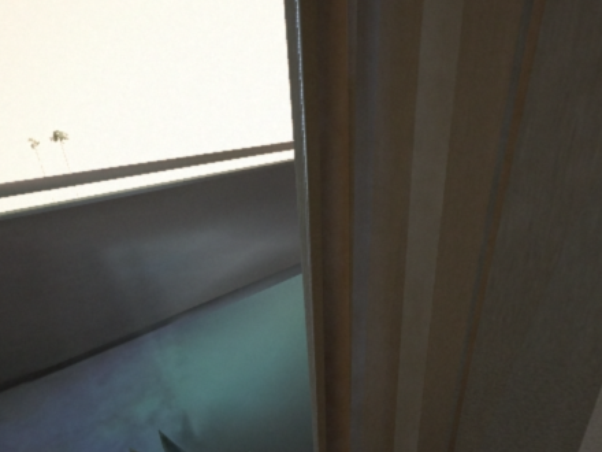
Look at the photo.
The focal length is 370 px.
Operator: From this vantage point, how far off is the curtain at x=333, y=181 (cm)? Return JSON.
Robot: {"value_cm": 9.2}
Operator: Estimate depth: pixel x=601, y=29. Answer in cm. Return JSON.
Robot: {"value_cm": 12.4}
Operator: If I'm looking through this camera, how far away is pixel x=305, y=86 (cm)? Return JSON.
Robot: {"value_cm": 7.3}
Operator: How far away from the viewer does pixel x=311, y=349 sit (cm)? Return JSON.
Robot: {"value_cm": 22.1}
